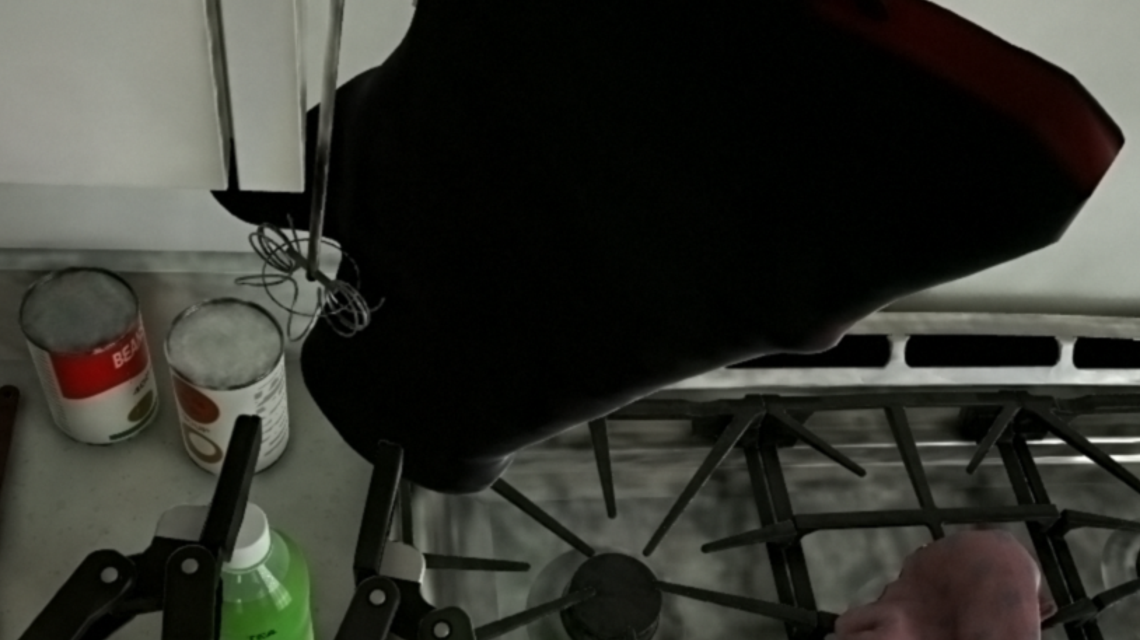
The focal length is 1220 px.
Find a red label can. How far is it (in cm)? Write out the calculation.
Position in the image: (65, 318)
Edge pixels: (62, 267), (125, 441)
Size in pixels = √((125 − 62)² + (441 − 267)²) = 185 px
Actual size ≈ 12.9 cm
Distance = focal length × actual size ÷ size in pixels = 1220 × 12.9 ÷ 185 = 85.1 cm
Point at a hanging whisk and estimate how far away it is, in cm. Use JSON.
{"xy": [317, 209], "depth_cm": 38.5}
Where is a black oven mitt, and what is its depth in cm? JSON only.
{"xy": [691, 175], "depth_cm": 31.1}
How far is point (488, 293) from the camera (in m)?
0.398
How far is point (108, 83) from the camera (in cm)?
32.0
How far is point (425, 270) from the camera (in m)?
0.411
